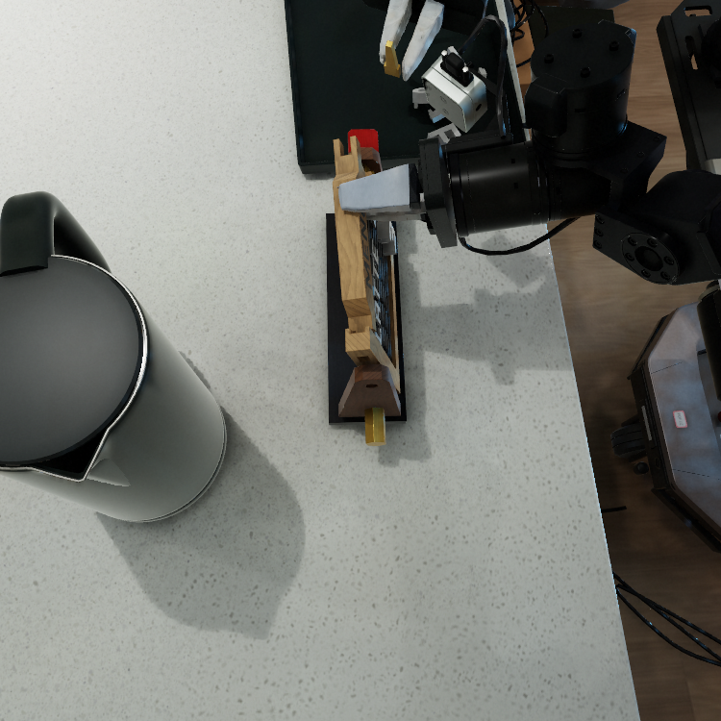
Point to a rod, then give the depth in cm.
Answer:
(376,428), 55.2 cm

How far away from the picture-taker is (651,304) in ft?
5.066

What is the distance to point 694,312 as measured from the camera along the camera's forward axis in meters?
1.244

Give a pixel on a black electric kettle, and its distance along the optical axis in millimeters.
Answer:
(120, 412), 357 millimeters

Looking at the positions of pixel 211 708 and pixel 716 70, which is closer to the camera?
pixel 211 708

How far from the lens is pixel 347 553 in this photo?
1.835 feet

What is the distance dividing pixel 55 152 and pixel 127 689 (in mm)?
525

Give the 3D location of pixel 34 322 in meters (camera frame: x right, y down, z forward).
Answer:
(-0.183, -0.021, 0.366)

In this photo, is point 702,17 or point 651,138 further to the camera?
point 702,17

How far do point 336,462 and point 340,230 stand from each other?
0.214 meters

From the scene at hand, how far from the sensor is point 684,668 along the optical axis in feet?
4.219

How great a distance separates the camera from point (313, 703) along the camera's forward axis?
52.1cm

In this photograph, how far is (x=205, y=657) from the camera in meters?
0.530

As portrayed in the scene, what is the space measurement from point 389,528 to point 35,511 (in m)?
0.307

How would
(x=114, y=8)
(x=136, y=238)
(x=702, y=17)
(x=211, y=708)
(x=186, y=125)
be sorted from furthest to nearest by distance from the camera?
(x=702, y=17)
(x=114, y=8)
(x=186, y=125)
(x=136, y=238)
(x=211, y=708)

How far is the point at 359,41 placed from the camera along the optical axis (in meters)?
0.737

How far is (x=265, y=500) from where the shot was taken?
0.572 meters

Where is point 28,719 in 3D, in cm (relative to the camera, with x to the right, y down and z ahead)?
(-26.1, 28.2, 51.3)

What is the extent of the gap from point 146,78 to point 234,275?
0.263 metres
